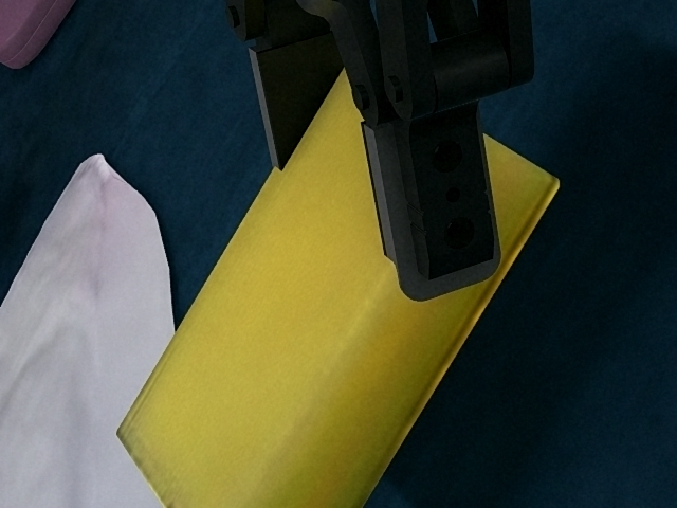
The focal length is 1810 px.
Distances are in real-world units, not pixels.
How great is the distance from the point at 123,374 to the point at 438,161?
0.241 meters

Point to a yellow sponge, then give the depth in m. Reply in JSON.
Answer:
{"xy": [319, 347], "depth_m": 0.362}

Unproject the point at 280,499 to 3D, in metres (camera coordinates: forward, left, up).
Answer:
(0.360, 0.011, -0.049)

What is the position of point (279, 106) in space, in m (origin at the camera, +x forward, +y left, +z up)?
(0.404, 0.013, 0.033)

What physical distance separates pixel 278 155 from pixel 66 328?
223 mm

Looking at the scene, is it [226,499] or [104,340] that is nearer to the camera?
[226,499]

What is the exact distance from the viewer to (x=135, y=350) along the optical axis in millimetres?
561

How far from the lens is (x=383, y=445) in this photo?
0.365 m

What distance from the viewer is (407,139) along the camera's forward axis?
33.6 cm

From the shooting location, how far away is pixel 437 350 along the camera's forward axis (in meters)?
0.363

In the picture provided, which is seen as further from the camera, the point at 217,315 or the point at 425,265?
the point at 217,315

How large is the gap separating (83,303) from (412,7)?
12.70 inches

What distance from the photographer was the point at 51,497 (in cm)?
55.9

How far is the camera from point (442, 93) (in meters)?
0.315

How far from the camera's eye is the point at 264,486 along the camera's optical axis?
358 millimetres

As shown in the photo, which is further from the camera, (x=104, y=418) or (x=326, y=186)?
(x=104, y=418)

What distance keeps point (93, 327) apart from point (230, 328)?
8.03 inches

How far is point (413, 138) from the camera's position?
1.102ft
